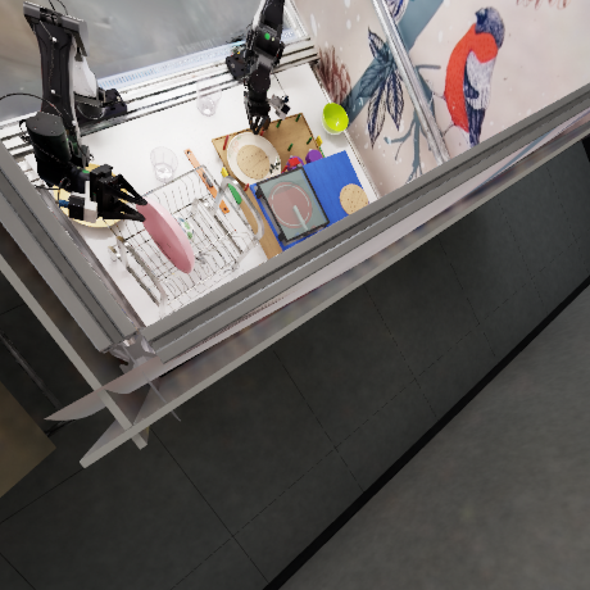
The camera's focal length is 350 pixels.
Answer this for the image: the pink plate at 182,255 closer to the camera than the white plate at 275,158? Yep
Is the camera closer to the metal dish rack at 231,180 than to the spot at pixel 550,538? Yep
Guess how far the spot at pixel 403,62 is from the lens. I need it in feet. 4.4
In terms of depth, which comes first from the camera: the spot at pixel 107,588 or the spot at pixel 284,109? spot at pixel 284,109
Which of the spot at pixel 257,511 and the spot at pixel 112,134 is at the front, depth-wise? spot at pixel 112,134
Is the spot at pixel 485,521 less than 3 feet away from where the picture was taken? Nope
